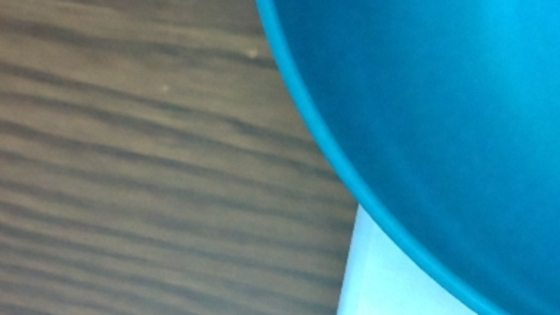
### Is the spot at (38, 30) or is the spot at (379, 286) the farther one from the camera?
the spot at (38, 30)

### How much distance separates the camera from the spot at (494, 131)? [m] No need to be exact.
approx. 0.30 m

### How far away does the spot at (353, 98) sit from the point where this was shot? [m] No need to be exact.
approx. 0.26 m

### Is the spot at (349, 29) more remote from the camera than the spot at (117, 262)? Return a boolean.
false

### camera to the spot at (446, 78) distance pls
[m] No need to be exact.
approx. 0.30 m

